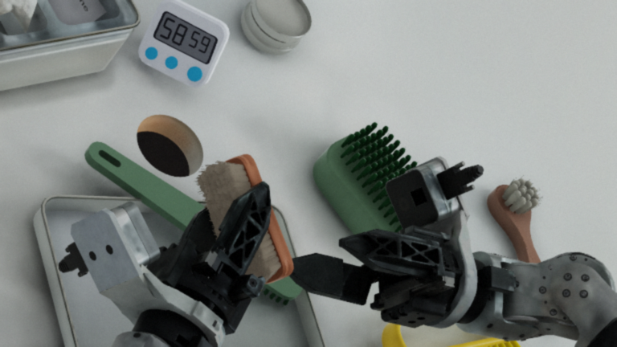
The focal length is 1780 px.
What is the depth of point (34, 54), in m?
1.34
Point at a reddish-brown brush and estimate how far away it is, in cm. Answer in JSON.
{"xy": [508, 207], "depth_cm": 157.2}
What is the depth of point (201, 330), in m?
1.13
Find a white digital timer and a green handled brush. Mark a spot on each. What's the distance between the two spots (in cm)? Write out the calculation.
White digital timer: at (197, 34), depth ≈ 143.6 cm
Green handled brush: at (128, 174), depth ≈ 135.4 cm
Difference in the image plane ≈ 12.3 cm
Depth difference = 143.6 - 135.4 = 8.2 cm
Total distance = sqrt(difference in the image plane^2 + depth difference^2) = sqrt(12.3^2 + 8.2^2) = 14.8 cm
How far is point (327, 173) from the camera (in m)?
1.48
